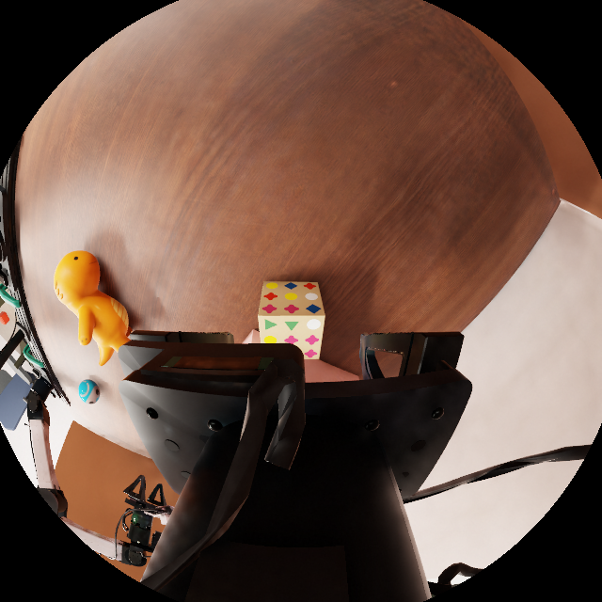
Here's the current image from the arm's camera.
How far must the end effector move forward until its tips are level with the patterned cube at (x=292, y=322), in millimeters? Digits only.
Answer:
35
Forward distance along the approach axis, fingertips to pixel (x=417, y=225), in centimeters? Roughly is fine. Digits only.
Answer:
7
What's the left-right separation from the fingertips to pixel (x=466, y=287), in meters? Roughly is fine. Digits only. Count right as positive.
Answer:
+0.23
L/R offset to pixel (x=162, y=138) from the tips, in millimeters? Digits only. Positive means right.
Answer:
-118
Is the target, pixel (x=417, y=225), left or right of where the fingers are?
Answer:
right
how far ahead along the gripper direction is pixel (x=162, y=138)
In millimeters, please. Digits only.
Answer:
20
